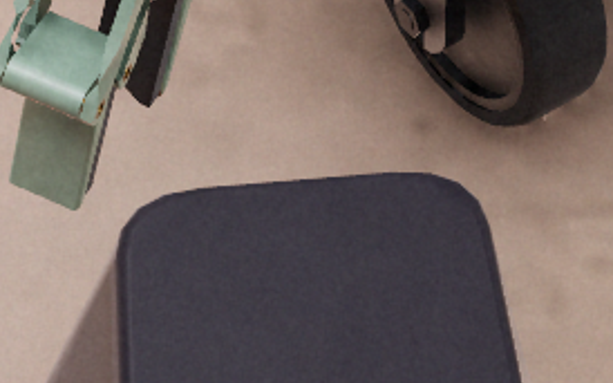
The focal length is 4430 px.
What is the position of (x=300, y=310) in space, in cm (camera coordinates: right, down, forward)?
(-0.2, 5.0, 187.4)

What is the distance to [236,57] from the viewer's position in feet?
7.434

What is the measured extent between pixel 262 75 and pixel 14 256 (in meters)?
0.170

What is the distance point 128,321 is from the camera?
1873 mm

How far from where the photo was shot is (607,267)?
217.3 centimetres

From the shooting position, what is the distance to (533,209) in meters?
2.198

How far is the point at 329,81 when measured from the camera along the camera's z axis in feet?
7.395

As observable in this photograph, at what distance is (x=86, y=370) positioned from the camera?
1.927 metres

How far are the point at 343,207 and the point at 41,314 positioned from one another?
29.3 centimetres

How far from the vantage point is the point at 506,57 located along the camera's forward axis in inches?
85.15

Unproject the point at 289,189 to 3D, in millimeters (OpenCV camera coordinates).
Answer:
(-7, -1, 1917)

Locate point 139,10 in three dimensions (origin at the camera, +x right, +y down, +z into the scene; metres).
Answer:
(-0.046, -0.050, 1.232)

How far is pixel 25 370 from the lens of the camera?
2137 millimetres

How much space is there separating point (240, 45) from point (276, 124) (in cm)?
5.7

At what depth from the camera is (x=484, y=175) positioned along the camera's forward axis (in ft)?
7.258
